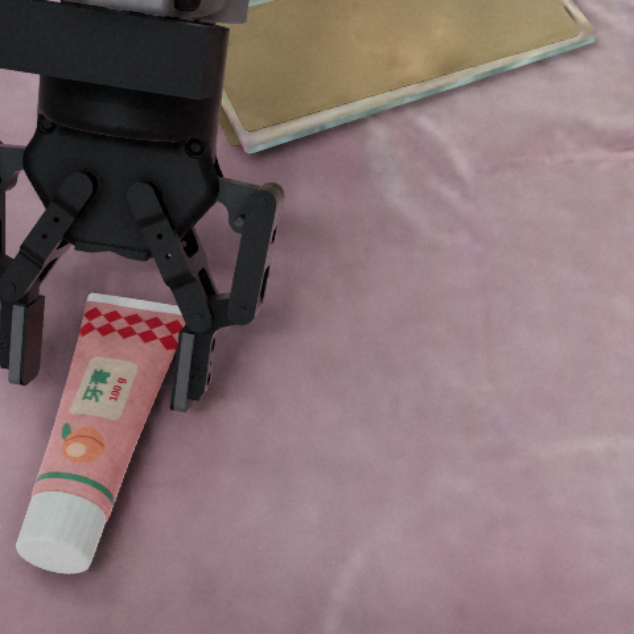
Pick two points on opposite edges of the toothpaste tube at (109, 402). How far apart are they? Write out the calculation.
True span: about 4.0 cm
Edge pixels: (64, 387), (147, 415)
Span in the image = sqrt((147 - 64)^2 + (415 - 387)^2) = 88 px
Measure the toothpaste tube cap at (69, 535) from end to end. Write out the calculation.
True span: about 3.2 cm
Edge pixels: (23, 520), (97, 544)
Span in the image = sqrt((97 - 23)^2 + (544 - 520)^2) = 78 px
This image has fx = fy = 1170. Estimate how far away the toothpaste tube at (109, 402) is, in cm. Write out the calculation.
Depth = focal length * true span / span in the image = 1170 * 4.0 / 88 = 53.2 cm
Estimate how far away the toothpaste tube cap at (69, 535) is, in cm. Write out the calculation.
Depth = focal length * true span / span in the image = 1170 * 3.2 / 78 = 48.0 cm
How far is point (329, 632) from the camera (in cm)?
49.3
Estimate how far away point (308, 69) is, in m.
0.644
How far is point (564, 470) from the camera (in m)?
0.536
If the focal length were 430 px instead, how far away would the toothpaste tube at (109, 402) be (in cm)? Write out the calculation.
Depth = focal length * true span / span in the image = 430 * 4.0 / 88 = 19.5 cm
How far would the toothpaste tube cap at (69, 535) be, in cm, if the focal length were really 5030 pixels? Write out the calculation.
Depth = focal length * true span / span in the image = 5030 * 3.2 / 78 = 206.4 cm
